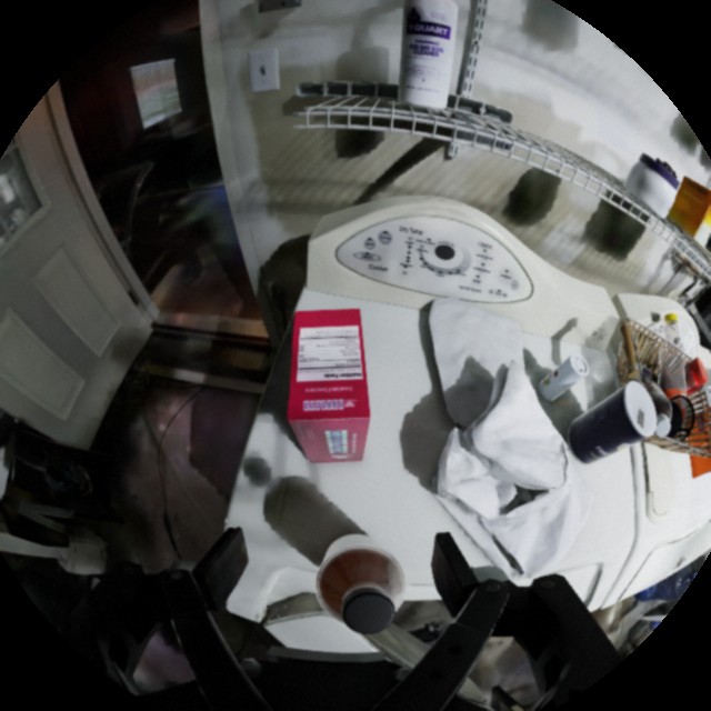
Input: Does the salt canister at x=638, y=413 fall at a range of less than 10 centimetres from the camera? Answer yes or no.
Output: No.
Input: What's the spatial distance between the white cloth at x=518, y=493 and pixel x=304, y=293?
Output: Around 45.8 centimetres.
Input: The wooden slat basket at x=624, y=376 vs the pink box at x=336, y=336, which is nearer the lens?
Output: The pink box.
